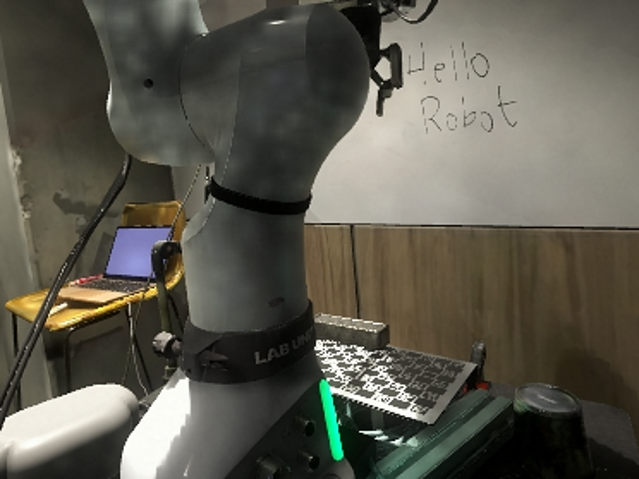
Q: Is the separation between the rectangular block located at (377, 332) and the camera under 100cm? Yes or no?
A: Yes.
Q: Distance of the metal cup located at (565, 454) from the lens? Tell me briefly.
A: It's 42.5cm away.
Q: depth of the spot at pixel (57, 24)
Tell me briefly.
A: 127.3cm, roughly.
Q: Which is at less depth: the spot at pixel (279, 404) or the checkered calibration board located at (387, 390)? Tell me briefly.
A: The spot at pixel (279, 404), by the look of it.
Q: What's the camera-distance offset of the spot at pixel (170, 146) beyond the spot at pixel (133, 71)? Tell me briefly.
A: I'd say 4.6cm.
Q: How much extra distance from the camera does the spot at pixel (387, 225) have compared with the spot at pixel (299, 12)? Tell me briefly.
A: The spot at pixel (387, 225) is 95.8cm farther back.
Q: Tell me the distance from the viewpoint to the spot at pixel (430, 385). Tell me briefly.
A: It's 50.0cm away.
